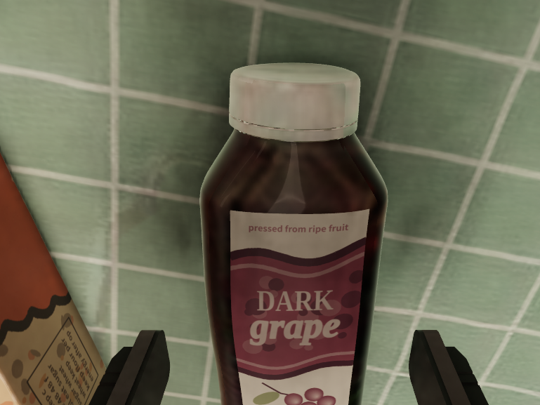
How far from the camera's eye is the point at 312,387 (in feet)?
0.523

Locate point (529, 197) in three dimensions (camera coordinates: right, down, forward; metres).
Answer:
(0.106, -0.002, 0.164)

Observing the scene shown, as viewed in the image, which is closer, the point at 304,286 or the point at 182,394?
the point at 304,286

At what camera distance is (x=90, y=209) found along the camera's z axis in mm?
176

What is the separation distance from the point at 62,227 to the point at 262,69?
0.112 metres

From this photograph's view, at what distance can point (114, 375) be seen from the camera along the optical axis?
0.420 feet

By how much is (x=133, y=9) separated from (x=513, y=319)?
0.207 meters

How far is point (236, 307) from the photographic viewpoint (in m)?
0.142

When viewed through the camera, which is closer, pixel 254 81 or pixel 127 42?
pixel 254 81

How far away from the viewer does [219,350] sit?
0.157 meters

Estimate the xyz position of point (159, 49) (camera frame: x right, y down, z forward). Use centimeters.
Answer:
(-3.8, -5.3, 14.7)

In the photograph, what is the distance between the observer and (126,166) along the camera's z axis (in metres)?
0.167

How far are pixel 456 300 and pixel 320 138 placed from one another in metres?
0.120

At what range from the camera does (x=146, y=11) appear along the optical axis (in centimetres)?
14.2

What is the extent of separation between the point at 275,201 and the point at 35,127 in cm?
10.1

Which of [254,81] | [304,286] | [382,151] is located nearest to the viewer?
[254,81]

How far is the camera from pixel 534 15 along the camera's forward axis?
13.6cm
